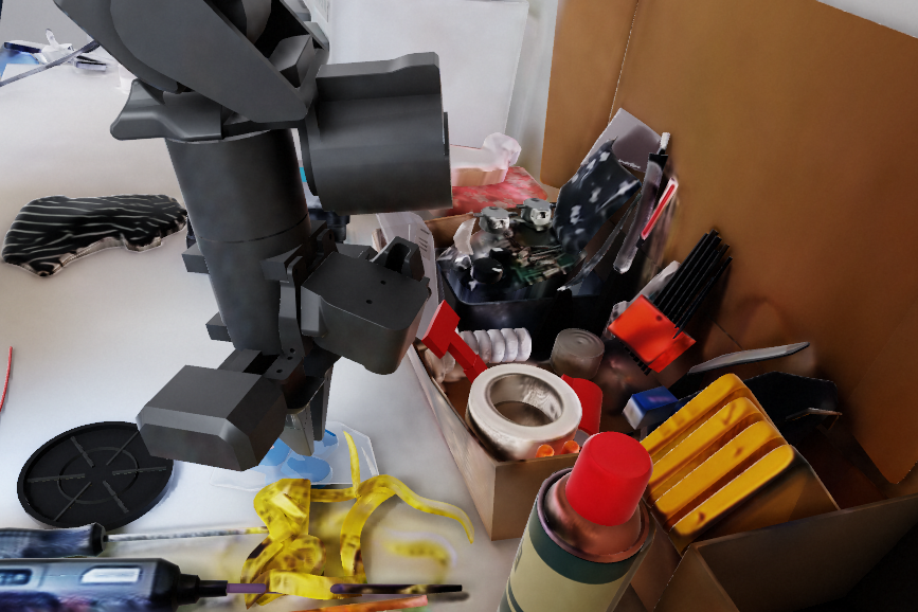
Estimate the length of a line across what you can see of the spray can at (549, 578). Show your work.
Real size ≈ 4.7 cm
Opposite edges: (513, 564), (609, 603)
Size in the image = √((609 − 513)² + (603 − 564)²) = 104 px
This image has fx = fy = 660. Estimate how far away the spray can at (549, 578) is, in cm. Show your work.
Distance from the camera = focal length × real size ÷ size in the image = 660 × 4.7 ÷ 104 = 29.8 cm
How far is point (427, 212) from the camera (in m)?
0.64
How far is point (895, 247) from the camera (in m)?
0.37
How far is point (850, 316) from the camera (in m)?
0.40
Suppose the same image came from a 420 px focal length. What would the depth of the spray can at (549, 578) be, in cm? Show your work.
Distance from the camera = focal length × real size ÷ size in the image = 420 × 4.7 ÷ 104 = 19.0 cm
